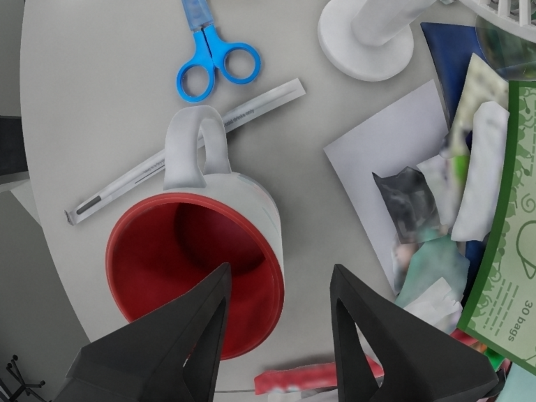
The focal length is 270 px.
Test item: indicate whether the pale green wrapper at pixel column 441, row 250 is located left or right of the gripper.
=> right
Are my finger tips less than 18 cm off from the white paper wrapped straw at pixel column 130, row 178?
=> yep
The cream wrapper at pixel column 474, row 93 within 7 cm of the fingers' ends?
=> nope
Work out how far left or right the spot at pixel column 457, row 158 is from the claw. No need to be exact.
=> 13 cm to the right
Given the wrist camera frame, should the end effector be moved up or down to point directly at the blue scissors at pixel column 218, row 60?
=> up
